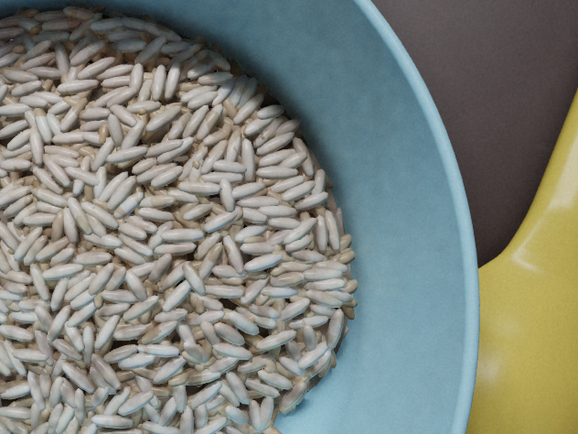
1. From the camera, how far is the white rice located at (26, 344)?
About 13.8 cm.
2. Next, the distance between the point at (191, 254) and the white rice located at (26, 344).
About 3.0 cm.
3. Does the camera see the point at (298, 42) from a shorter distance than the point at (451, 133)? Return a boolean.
True
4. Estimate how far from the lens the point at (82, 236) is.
About 13.6 cm.
